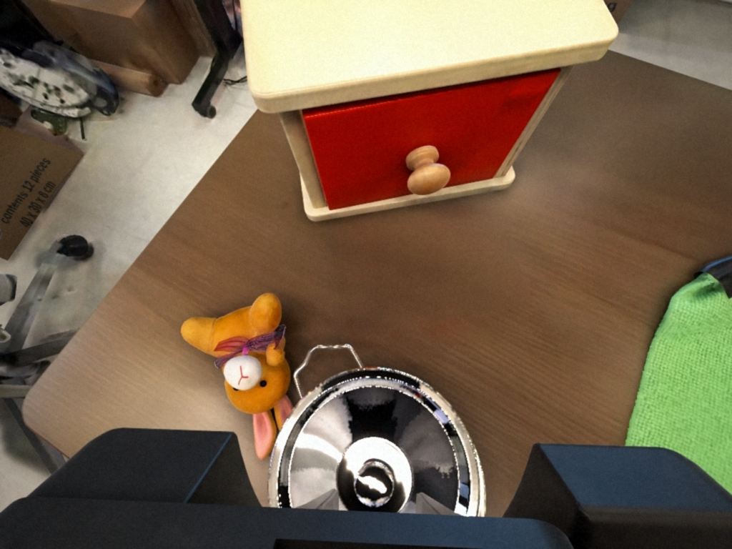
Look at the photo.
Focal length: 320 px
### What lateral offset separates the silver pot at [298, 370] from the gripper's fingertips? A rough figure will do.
4 centimetres left

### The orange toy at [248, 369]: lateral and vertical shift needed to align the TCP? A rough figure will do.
7 centimetres left and 4 centimetres up

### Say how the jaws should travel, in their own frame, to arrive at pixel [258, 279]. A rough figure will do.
8 centimetres left, 7 centimetres up and 10 centimetres forward

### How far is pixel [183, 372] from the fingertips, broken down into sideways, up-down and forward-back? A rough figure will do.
12 centimetres left, 2 centimetres up and 7 centimetres forward

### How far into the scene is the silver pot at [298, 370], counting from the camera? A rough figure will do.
17 centimetres

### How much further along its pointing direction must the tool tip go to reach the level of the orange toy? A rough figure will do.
4 centimetres

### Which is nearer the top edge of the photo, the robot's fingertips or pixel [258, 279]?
pixel [258, 279]

